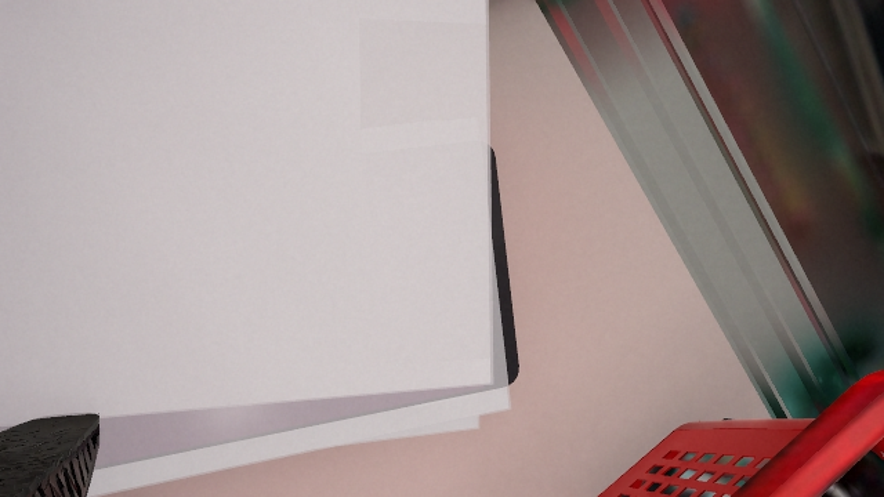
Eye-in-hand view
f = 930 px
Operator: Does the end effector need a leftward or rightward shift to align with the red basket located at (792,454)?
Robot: right
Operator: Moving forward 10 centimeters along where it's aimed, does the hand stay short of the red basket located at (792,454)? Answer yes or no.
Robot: no
